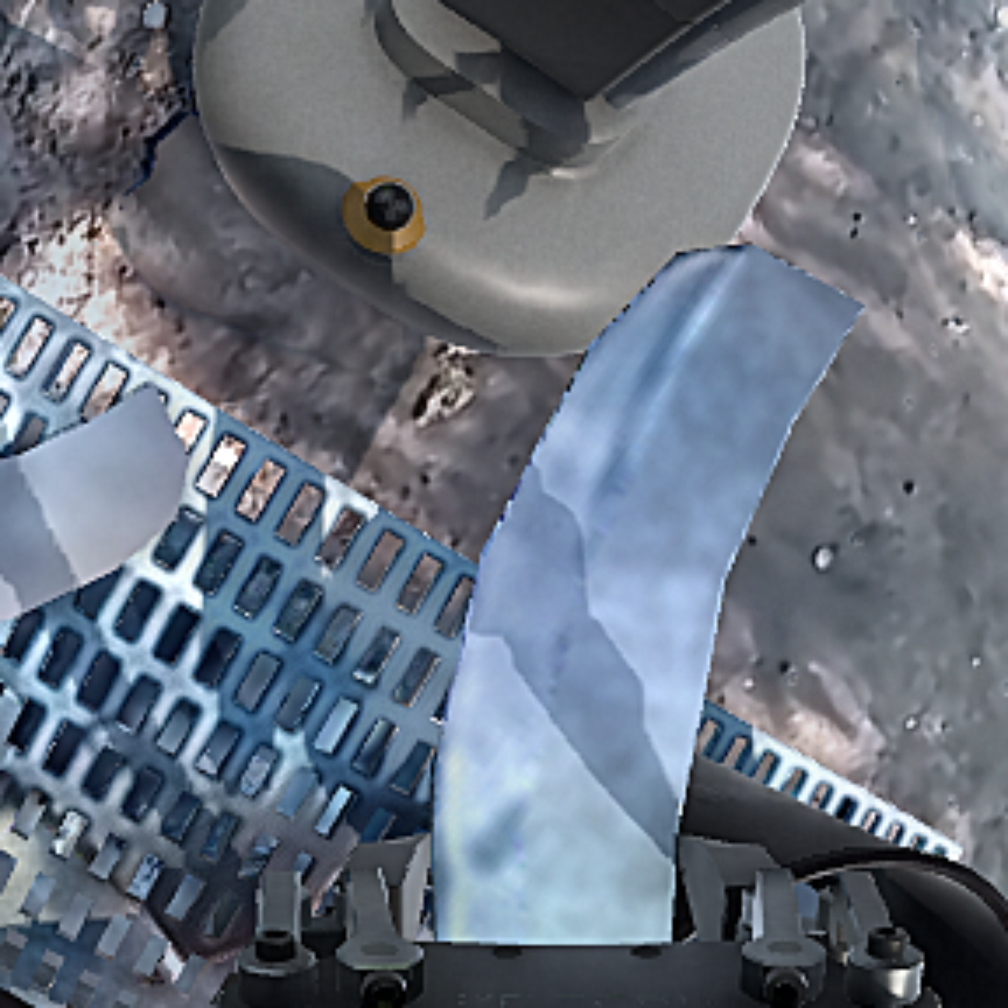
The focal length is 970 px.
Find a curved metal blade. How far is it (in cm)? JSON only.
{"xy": [558, 635], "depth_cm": 22.4}
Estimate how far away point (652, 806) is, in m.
0.216
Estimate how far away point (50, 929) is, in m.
0.384
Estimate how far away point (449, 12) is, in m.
0.697
